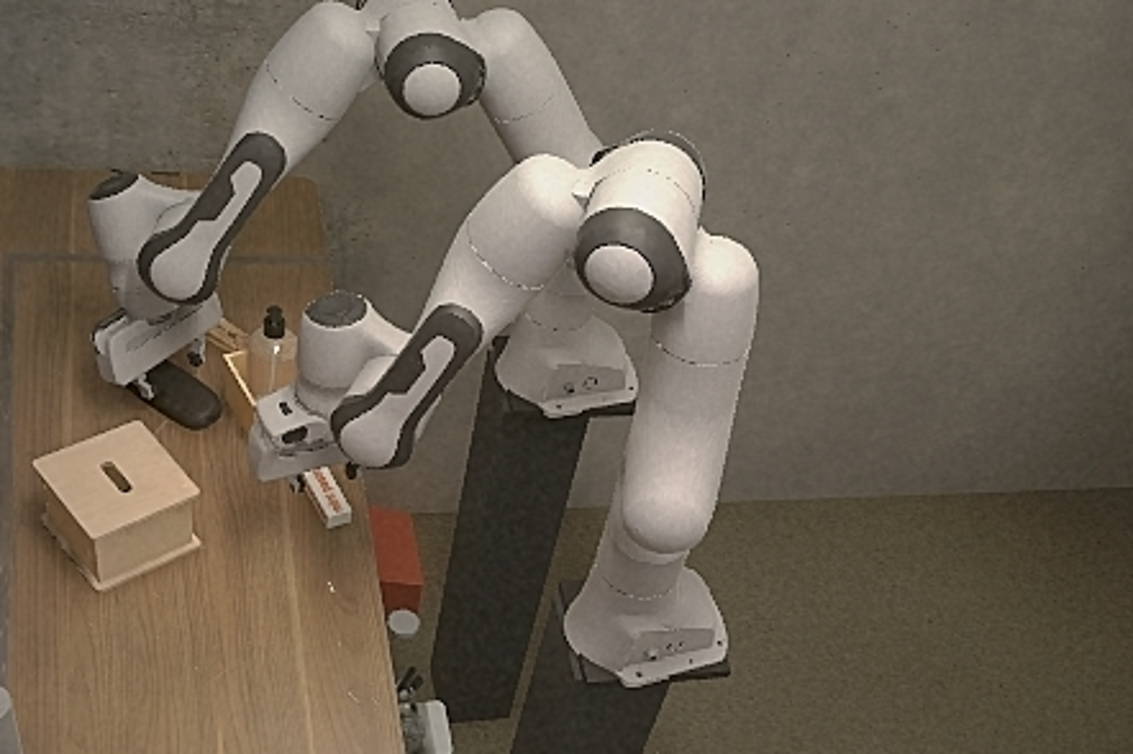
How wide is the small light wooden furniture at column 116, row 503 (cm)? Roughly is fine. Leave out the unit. 20
